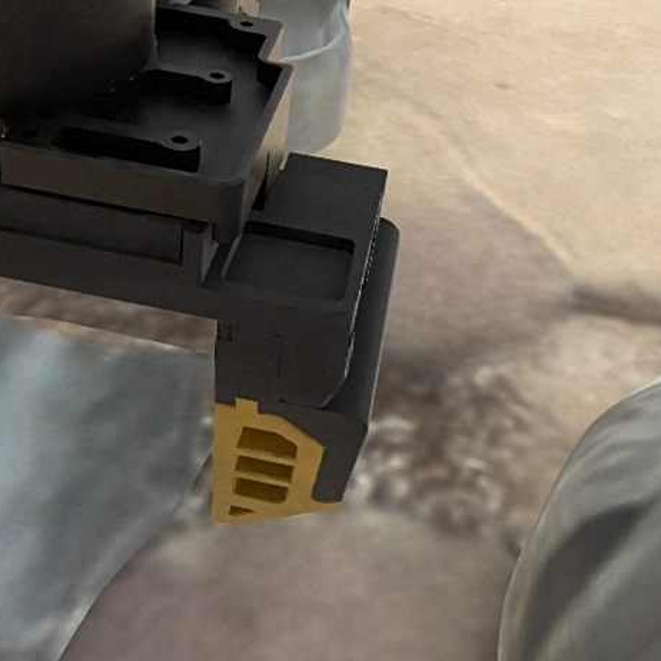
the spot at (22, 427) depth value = 22 cm.
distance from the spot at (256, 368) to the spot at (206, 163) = 3 cm.
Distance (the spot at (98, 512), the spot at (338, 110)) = 15 cm.
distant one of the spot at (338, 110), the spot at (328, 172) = The spot at (338, 110).
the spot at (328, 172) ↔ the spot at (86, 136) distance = 6 cm.
